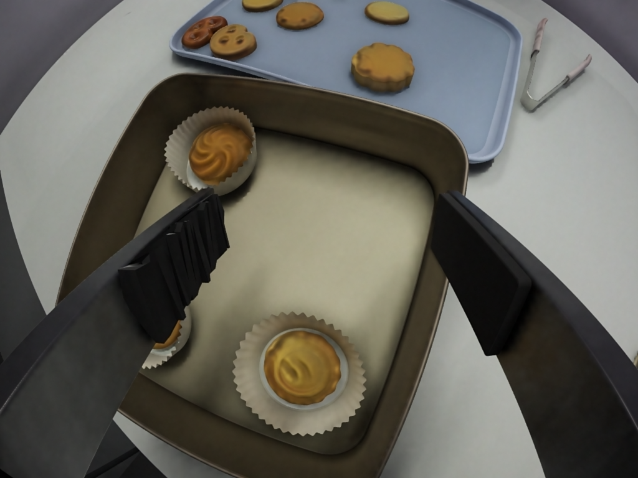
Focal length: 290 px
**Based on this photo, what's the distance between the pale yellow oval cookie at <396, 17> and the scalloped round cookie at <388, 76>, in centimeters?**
9.3 centimeters

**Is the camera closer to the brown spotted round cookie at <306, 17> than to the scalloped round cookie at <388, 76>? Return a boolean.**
False

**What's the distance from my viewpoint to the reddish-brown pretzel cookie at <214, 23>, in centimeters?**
21.2 centimeters

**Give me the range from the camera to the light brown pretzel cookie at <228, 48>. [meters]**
0.196 meters

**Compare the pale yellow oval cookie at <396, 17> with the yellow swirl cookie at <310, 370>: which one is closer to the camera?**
The yellow swirl cookie

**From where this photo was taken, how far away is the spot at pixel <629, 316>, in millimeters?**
138 millimeters

